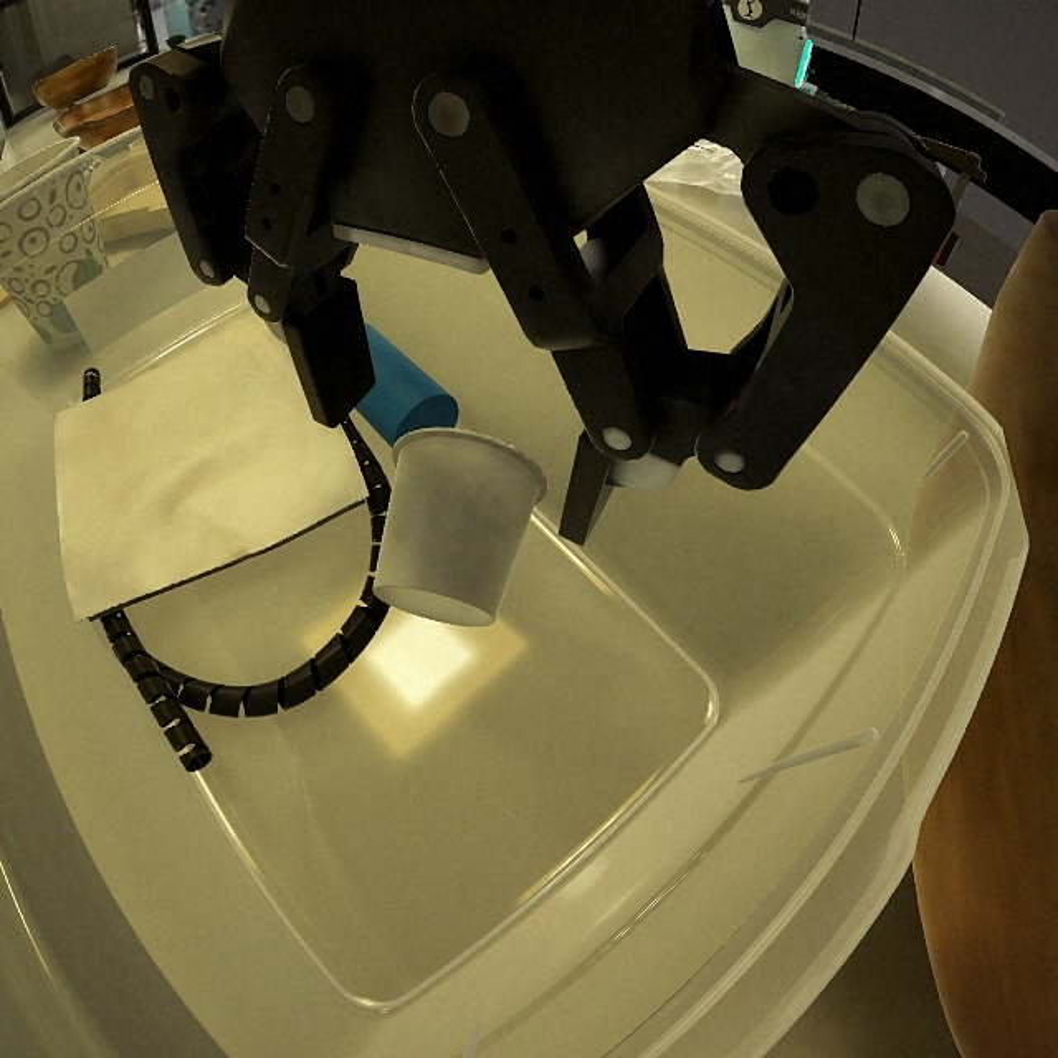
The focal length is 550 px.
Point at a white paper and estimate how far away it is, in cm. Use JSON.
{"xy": [174, 478], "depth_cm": 18.1}
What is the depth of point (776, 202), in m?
0.049
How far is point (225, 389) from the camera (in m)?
0.204
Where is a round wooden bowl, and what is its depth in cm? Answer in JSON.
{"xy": [96, 81], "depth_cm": 89.0}
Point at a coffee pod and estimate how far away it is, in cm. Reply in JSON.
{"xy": [457, 529], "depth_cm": 14.2}
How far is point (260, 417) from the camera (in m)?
0.199
